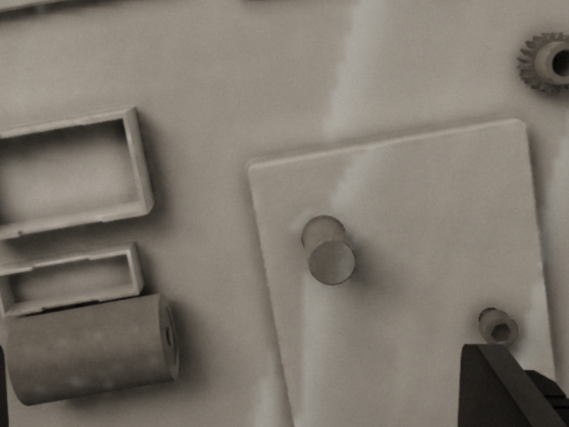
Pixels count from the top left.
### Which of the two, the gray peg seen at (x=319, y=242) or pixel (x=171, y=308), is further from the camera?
Looks like pixel (x=171, y=308).

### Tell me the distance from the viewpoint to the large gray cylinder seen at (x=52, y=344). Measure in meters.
I'd estimate 0.29 metres.

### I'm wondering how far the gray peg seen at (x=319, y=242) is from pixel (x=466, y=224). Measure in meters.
They're about 0.07 metres apart.

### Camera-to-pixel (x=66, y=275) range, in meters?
The depth is 0.32 metres.

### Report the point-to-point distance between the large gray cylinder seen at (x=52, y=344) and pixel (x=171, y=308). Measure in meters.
Estimated: 0.05 metres.

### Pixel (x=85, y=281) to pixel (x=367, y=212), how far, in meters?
My estimate is 0.12 metres.

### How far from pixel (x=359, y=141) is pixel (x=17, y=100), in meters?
Somewhere around 0.13 metres.

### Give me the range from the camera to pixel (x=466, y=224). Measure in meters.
Around 0.30 metres.

